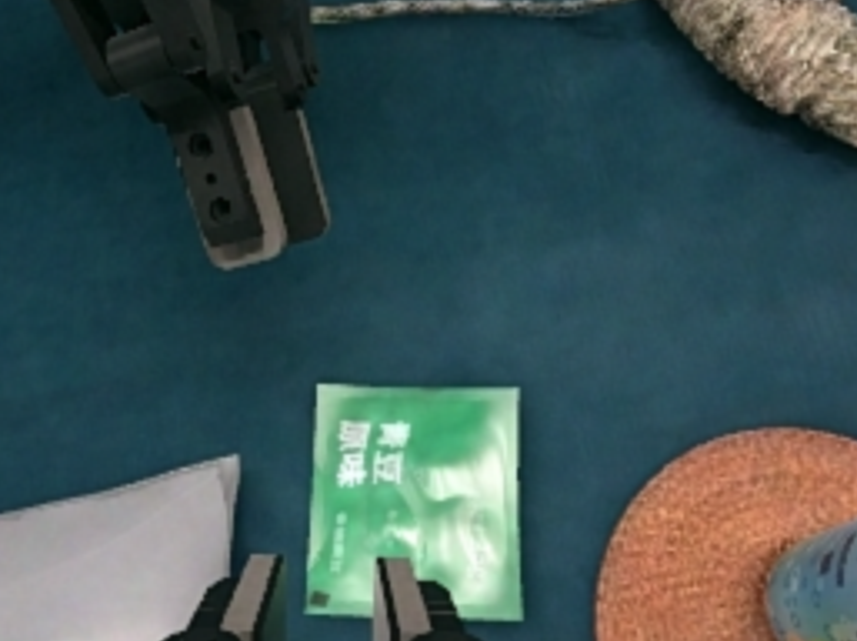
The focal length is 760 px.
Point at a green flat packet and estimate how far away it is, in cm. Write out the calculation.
Pixel: (395, 482)
Edges: (313, 500), (516, 504)
Size in the image = sqrt((516 - 313)^2 + (504 - 500)^2) = 203 px
Real size ≈ 8.6 cm
Distance = focal length * real size / size in the image = 760 * 8.6 / 203 = 32.2 cm
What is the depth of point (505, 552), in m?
0.304
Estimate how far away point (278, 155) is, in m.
0.232
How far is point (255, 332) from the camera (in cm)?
35.5
